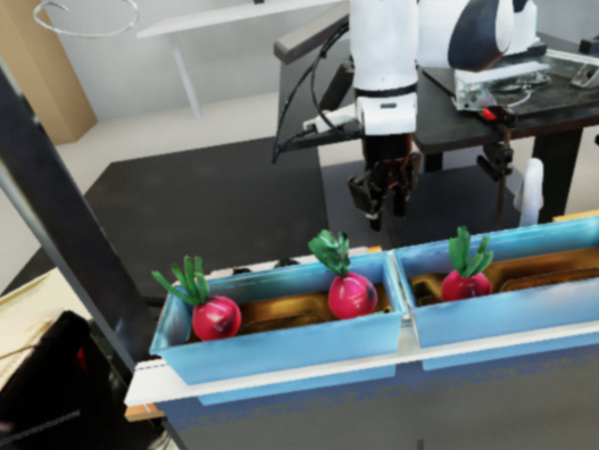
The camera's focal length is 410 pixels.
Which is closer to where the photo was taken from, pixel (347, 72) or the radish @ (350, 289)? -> the radish @ (350, 289)
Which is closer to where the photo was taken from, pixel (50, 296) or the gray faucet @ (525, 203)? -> the gray faucet @ (525, 203)
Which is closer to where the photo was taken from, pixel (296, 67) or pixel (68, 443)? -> pixel (68, 443)
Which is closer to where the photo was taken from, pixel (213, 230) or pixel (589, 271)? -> pixel (589, 271)
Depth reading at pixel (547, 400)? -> 0.572 metres
